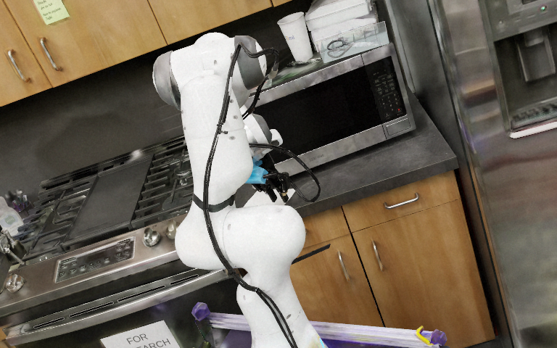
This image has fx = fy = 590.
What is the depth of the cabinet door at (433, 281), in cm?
187.6
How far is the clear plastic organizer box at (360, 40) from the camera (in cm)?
170.4
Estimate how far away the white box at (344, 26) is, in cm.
181.9
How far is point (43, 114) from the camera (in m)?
2.19
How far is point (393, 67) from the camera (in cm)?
172.3
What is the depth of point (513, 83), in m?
1.41
